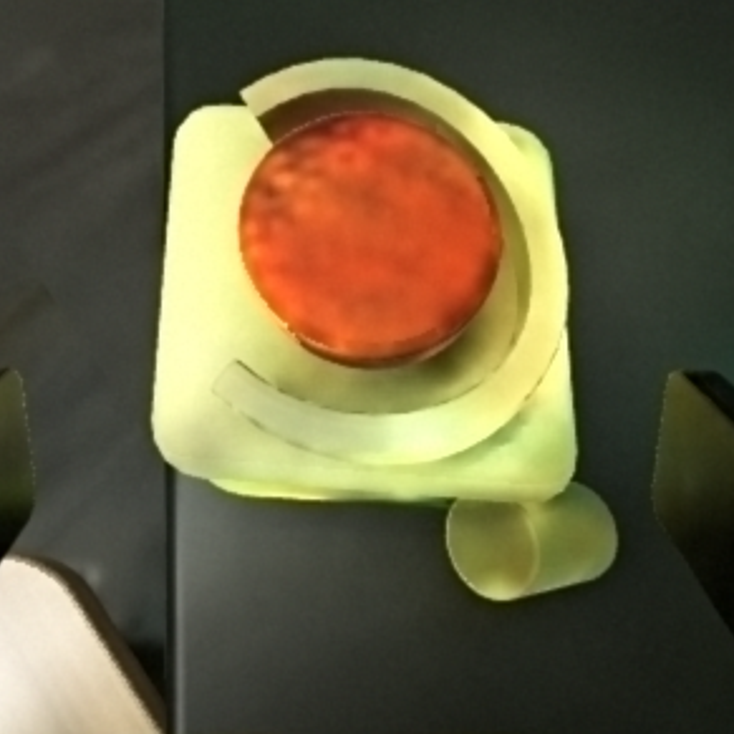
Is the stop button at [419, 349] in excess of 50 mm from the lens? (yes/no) yes
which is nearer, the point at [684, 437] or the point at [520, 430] the point at [684, 437]
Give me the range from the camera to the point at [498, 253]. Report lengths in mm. 122 mm
